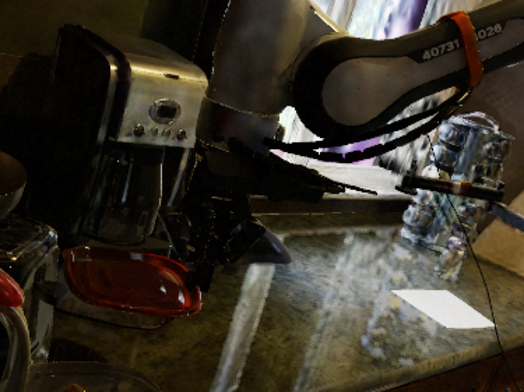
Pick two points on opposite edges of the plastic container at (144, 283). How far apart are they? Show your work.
Actual size: about 15.8 cm
Edges: (64, 273), (199, 290)
Apparent size = sqrt((199 - 64)^2 + (290 - 273)^2) = 136 px
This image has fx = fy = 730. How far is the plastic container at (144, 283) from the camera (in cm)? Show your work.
Distance = focal length * actual size / apparent size = 730 * 15.8 / 136 = 84.8 cm
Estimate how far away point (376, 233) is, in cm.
194.1
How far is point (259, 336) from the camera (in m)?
1.136
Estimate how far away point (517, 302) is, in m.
1.702
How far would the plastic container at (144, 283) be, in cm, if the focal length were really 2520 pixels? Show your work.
Distance = focal length * actual size / apparent size = 2520 * 15.8 / 136 = 292.8 cm
